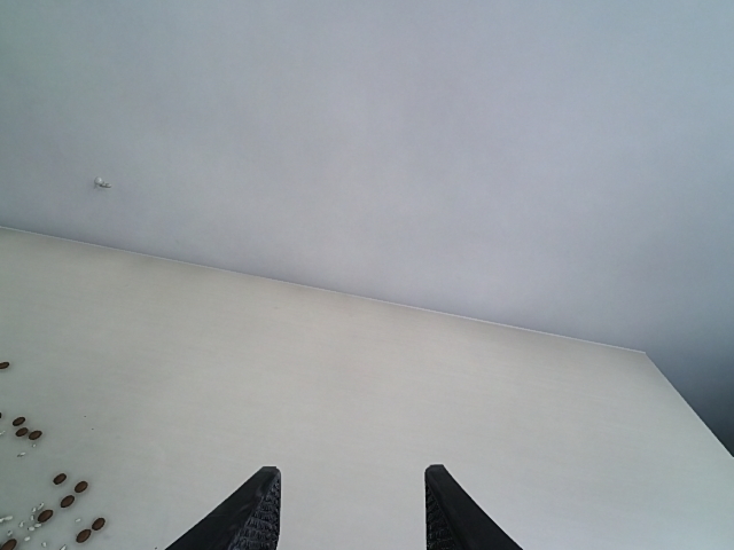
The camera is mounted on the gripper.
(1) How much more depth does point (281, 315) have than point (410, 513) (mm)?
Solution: 160
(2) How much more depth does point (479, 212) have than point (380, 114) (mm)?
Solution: 52
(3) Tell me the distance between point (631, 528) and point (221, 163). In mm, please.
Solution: 605
